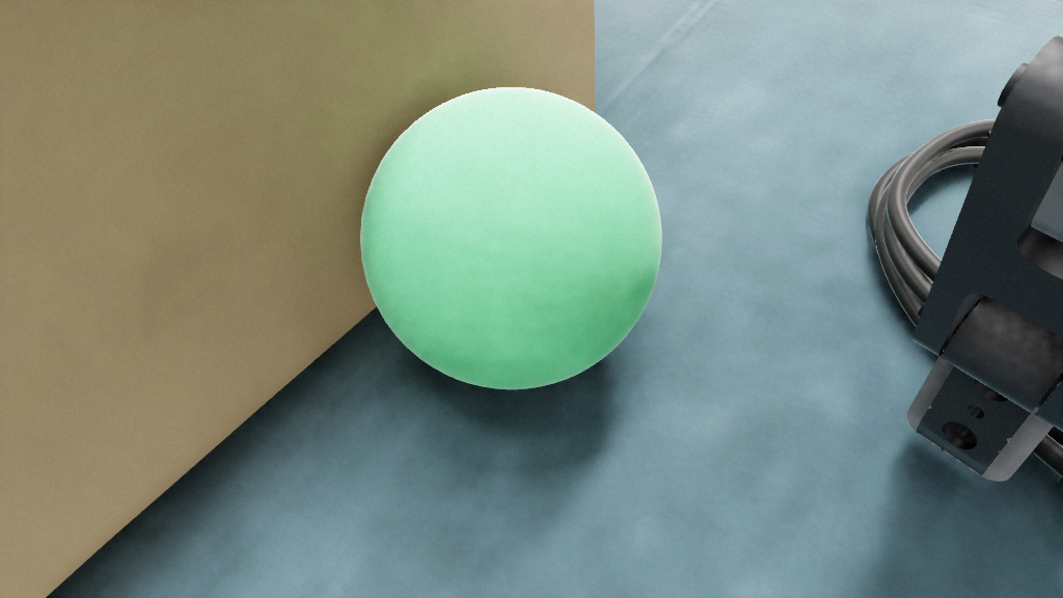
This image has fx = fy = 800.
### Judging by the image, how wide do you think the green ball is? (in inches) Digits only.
2.3

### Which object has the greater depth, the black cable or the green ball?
black cable

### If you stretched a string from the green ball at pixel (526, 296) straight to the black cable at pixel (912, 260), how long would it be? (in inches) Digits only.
4.3

